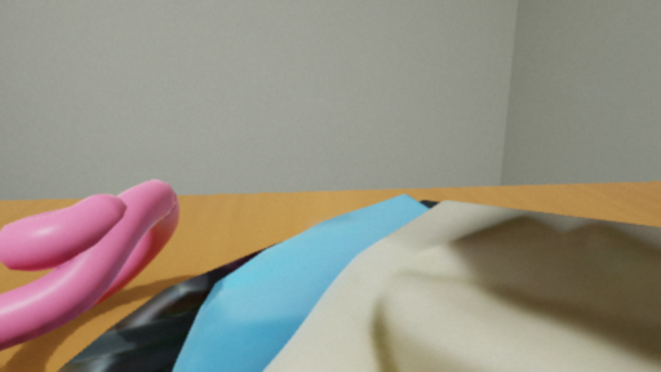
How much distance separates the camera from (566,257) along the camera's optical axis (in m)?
0.124

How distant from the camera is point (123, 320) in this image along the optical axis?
5.90 inches

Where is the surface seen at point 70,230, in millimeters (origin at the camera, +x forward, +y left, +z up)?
(107, 59, -10)

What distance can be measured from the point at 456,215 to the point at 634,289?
5.5 cm

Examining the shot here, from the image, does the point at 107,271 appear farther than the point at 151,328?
No

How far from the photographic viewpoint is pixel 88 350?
136 mm

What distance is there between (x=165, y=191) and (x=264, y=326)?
4.9 cm

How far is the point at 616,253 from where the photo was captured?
123 mm

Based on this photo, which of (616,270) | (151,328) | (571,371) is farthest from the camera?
(151,328)

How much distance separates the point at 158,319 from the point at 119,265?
1.76 inches

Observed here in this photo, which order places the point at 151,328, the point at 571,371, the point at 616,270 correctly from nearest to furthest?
the point at 571,371 < the point at 616,270 < the point at 151,328

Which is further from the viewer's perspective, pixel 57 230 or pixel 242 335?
pixel 242 335

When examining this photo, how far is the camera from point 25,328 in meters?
0.102

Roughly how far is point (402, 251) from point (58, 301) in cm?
8.9

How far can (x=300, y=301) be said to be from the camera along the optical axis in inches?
5.60

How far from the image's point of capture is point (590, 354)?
96 mm

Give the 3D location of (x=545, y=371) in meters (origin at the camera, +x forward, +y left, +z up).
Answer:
(0.093, -0.043, -0.037)

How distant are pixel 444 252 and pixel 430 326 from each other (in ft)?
0.103

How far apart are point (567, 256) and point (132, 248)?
0.112 metres

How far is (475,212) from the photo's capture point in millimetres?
153

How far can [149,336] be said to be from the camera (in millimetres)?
144

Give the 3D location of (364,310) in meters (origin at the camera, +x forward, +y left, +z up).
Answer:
(0.118, -0.009, -0.031)

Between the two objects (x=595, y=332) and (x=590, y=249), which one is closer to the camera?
(x=595, y=332)
